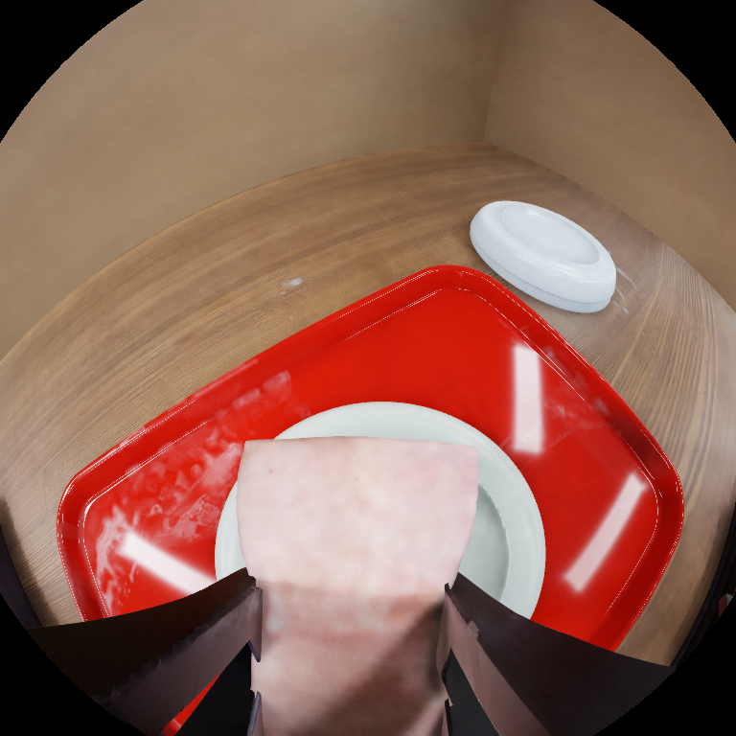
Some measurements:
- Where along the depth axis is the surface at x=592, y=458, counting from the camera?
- It's about 157mm away.
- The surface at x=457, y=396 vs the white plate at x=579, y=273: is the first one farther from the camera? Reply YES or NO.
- NO
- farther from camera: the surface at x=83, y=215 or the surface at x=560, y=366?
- My answer is the surface at x=83, y=215.
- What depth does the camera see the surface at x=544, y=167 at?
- The depth is 497mm.
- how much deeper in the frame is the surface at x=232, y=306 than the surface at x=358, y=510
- The surface at x=232, y=306 is 180mm farther back.
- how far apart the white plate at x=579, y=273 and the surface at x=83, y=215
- Around 589mm.
